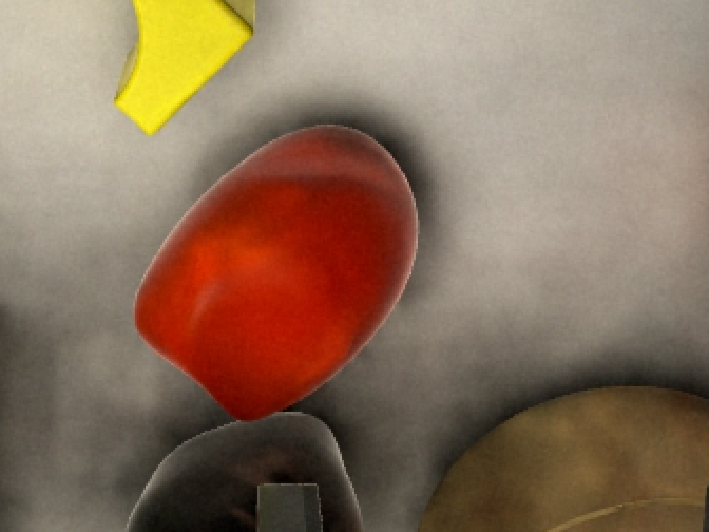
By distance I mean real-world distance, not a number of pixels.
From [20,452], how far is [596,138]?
15.6 centimetres

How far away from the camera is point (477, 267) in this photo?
31.7 cm

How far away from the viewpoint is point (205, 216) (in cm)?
26.8

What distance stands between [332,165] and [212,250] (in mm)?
33

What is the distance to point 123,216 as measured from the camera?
30.4 cm

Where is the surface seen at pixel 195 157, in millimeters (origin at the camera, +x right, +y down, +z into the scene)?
(-35, -24, 299)

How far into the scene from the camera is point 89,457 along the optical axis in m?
0.331

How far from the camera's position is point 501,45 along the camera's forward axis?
0.968ft

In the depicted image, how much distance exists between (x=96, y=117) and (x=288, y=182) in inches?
2.06

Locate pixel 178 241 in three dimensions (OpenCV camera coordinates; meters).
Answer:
(-0.035, -0.005, 0.268)

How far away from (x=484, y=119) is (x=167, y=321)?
0.282 ft

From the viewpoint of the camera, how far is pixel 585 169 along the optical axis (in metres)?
0.309

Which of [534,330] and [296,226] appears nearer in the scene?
[296,226]

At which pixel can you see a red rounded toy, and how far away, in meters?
(323, 267), 0.265 meters

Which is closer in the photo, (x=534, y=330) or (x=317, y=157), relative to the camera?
(x=317, y=157)

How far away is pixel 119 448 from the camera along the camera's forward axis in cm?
33.0

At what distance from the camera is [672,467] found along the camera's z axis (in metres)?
0.298
